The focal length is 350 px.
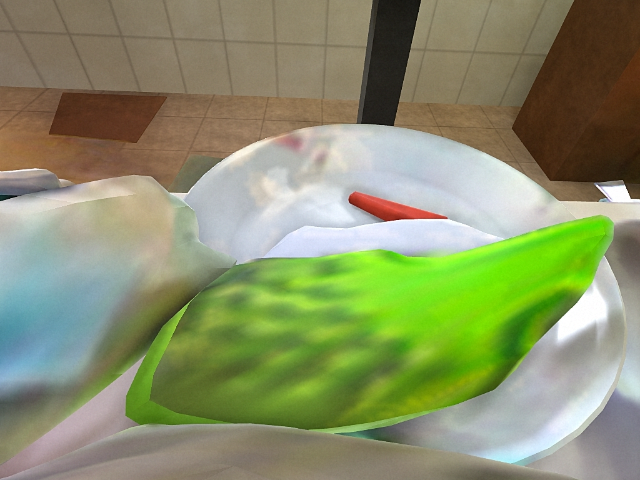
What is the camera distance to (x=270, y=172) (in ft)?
0.661

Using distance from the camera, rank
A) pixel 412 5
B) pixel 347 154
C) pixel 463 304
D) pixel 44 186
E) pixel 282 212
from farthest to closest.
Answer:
pixel 412 5 > pixel 347 154 > pixel 282 212 > pixel 44 186 > pixel 463 304

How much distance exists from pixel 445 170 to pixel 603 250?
0.097 meters

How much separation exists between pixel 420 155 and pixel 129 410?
0.192 m

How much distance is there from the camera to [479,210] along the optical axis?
0.197 meters

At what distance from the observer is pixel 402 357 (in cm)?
10.6

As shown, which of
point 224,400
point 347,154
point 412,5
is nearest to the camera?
point 224,400

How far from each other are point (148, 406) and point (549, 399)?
0.126 meters

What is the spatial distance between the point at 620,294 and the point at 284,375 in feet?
0.451

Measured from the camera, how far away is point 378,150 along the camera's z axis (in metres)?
0.218

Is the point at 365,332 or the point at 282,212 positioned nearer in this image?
the point at 365,332

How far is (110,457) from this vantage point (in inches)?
2.85

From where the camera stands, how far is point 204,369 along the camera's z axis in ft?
0.332

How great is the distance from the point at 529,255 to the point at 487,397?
54mm

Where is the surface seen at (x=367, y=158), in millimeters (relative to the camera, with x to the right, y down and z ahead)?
(30, -51, 218)

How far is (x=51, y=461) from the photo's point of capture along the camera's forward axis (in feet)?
0.275

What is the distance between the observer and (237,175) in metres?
0.189

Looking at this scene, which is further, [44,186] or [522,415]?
[44,186]

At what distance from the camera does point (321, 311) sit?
0.385ft

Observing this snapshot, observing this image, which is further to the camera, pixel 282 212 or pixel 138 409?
pixel 282 212

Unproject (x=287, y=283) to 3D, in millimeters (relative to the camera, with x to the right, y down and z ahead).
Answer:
(-12, 16, 127)

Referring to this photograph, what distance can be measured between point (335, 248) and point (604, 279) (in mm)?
114

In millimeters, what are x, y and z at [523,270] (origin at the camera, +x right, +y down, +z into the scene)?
(72, 11, 122)
